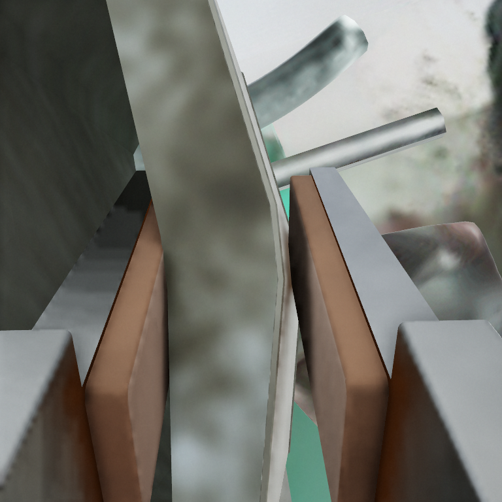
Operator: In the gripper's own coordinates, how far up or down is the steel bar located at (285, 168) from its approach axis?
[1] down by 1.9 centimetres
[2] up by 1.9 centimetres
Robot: 1
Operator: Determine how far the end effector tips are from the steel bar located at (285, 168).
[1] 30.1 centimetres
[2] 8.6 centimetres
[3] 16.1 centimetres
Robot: 2
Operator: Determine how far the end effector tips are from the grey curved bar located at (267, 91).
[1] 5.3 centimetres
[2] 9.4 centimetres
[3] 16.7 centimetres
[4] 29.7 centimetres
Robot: 2
